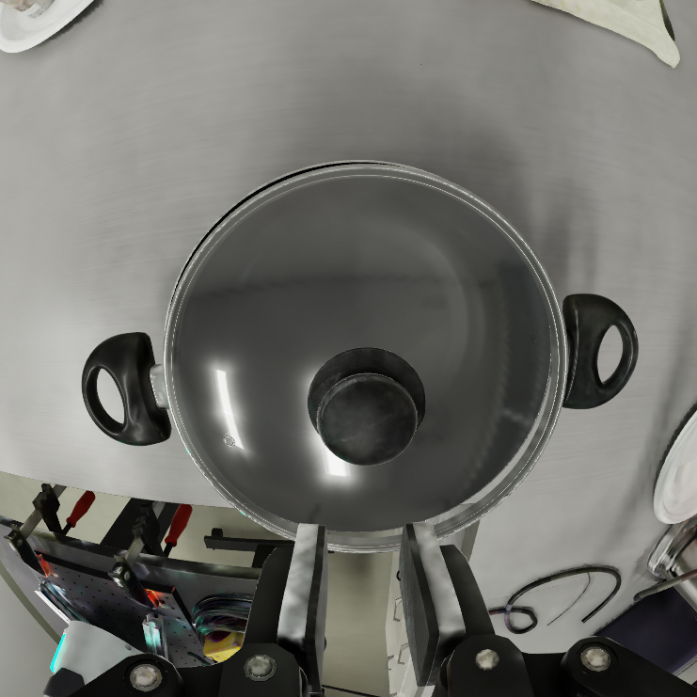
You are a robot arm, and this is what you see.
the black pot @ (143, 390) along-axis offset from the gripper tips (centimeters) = 13.1
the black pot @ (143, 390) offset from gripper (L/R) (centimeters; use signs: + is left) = 13.6
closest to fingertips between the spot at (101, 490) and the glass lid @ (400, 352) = glass lid @ (400, 352)
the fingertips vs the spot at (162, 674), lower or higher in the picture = higher
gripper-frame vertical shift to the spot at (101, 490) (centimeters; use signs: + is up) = -17.7
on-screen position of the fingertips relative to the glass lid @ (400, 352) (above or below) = below
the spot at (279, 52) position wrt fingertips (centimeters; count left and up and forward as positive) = (6.1, 26.8, 21.0)
